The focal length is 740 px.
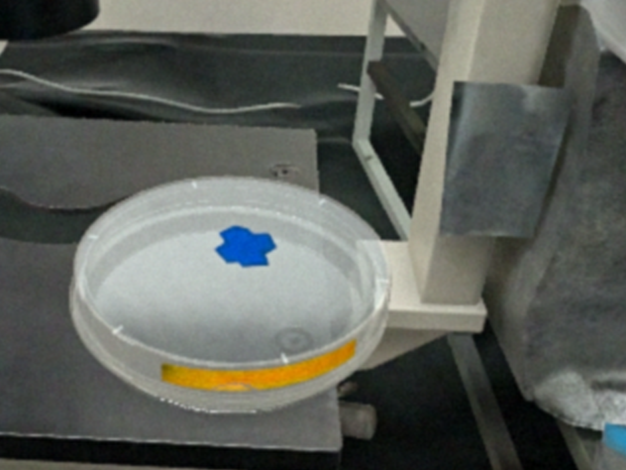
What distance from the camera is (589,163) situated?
0.672 ft

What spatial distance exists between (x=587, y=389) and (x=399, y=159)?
19.37 inches

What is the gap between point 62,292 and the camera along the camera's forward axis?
22.4 centimetres

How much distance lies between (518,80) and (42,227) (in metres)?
0.461

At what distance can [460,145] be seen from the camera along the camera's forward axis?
0.712 ft

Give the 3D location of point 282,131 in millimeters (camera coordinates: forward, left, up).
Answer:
(328, 15, 46)

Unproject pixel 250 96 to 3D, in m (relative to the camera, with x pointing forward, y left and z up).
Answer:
(0.828, 0.072, 0.156)

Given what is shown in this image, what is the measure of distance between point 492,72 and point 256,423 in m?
0.112

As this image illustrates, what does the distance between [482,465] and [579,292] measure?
0.720ft

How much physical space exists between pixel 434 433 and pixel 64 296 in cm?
27.2

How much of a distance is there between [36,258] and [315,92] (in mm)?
642

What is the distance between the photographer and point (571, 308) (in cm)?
23.0

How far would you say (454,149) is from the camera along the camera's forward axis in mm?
218

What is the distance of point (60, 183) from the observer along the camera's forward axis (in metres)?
0.276

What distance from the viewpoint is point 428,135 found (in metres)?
0.249

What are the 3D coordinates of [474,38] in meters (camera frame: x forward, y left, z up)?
(0.200, -0.041, 0.051)

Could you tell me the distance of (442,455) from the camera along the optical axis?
42.0 cm

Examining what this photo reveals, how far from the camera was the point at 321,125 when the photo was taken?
76.7 cm

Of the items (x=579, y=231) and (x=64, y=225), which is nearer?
(x=579, y=231)
